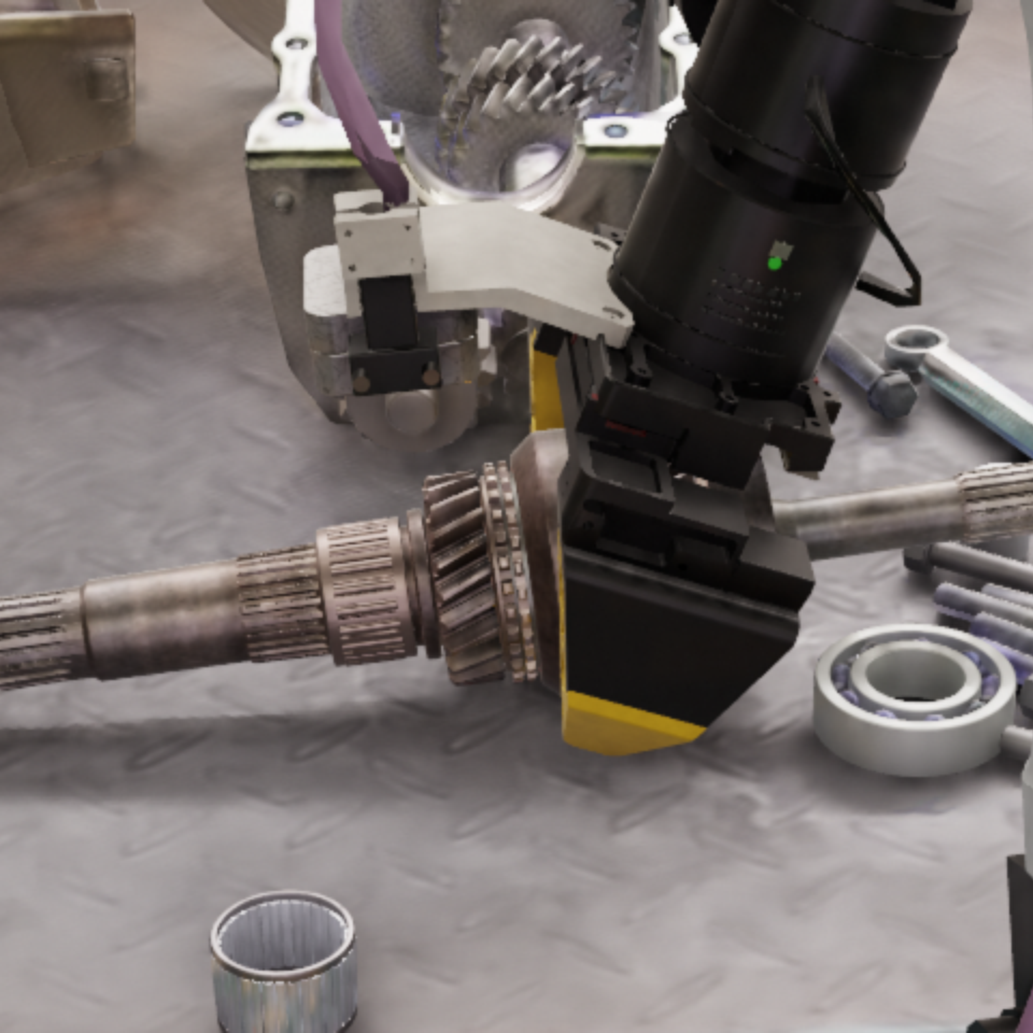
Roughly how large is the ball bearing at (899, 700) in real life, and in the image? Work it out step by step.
Real span ≈ 5.1 cm
Endpoints: (814, 700), (1015, 700)
Span in pixels = 1015 - 814 = 201 px
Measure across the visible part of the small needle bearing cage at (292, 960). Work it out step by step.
Real span ≈ 3.2 cm
Endpoints: (211, 960), (357, 960)
Span in pixels = 357 - 211 = 146 px
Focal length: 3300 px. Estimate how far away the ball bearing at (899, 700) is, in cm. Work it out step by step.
Distance = focal length * real span / span in pixels = 3300 * 5.1 / 201 = 83.7 cm
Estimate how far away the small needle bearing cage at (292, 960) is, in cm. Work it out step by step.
Distance = focal length * real span / span in pixels = 3300 * 3.2 / 146 = 72.3 cm
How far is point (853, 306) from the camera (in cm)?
107.1
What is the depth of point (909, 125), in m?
0.788
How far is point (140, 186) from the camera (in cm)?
114.5
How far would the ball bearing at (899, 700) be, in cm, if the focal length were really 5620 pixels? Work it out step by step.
Distance = focal length * real span / span in pixels = 5620 * 5.1 / 201 = 142.6 cm
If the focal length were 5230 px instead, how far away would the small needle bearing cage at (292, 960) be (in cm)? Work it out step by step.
Distance = focal length * real span / span in pixels = 5230 * 3.2 / 146 = 114.6 cm
